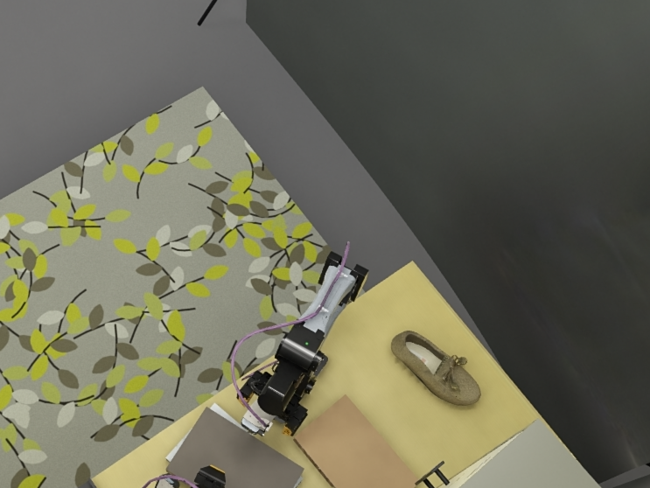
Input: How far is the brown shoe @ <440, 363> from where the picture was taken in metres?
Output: 2.15 m.
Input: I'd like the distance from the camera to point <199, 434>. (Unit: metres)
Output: 2.02 m.
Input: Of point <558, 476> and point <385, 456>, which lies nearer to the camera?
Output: Point <558, 476>.
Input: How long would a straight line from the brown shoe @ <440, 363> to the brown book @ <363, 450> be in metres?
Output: 0.28 m.
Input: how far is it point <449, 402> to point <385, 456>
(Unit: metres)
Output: 0.21 m.
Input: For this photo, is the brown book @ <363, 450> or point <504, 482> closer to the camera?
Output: Point <504, 482>.
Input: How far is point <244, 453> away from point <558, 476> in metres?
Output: 0.97 m.
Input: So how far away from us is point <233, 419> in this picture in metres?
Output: 2.08 m.
